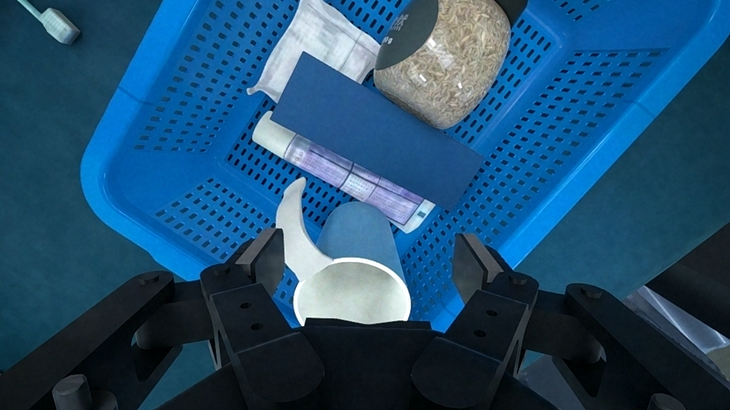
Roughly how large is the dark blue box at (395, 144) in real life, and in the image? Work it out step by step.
Actual size ≈ 16.1 cm
Opposite edges: (286, 84), (468, 185)
Apparent size = √((468 − 286)² + (185 − 84)²) = 208 px
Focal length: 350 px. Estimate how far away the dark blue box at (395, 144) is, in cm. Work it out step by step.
Depth = focal length × actual size ÷ apparent size = 350 × 16.1 ÷ 208 = 27.1 cm
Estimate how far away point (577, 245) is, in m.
0.34
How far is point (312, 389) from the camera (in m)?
0.06
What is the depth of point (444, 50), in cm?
21.9
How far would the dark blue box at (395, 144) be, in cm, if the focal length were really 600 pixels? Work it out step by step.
Depth = focal length × actual size ÷ apparent size = 600 × 16.1 ÷ 208 = 46.4 cm
